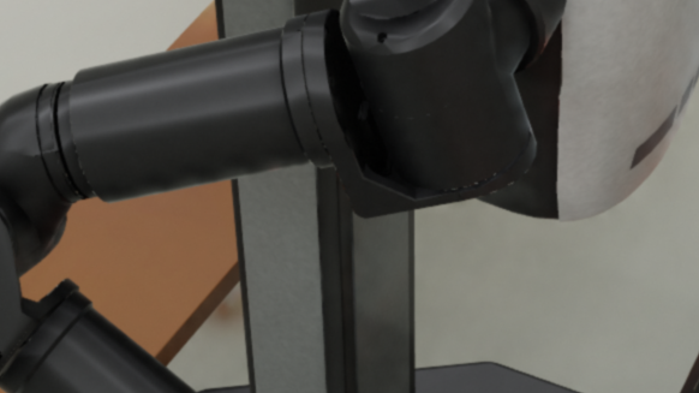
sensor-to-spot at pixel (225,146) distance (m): 1.52
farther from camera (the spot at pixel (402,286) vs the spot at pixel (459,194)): spot at pixel (402,286)
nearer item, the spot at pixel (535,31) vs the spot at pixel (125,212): spot at pixel (535,31)
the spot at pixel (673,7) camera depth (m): 1.62
